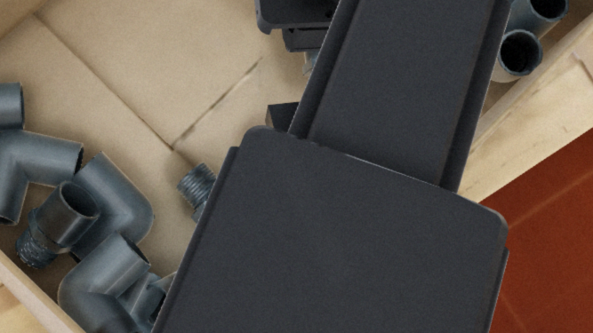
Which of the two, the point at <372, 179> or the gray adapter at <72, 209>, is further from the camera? It would be the gray adapter at <72, 209>.
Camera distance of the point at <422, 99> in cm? 42.3 centimetres, roughly.
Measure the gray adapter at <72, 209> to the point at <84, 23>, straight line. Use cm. Somewhere around 12.1 centimetres.
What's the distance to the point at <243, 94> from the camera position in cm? The camera is 72.5 centimetres from the point at <243, 94>.
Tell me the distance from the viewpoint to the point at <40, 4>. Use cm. 70.9 centimetres.
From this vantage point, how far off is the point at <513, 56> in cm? The point at <513, 56> sits about 74.4 centimetres away.
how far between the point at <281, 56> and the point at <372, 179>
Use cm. That's roughly 36.4 centimetres.
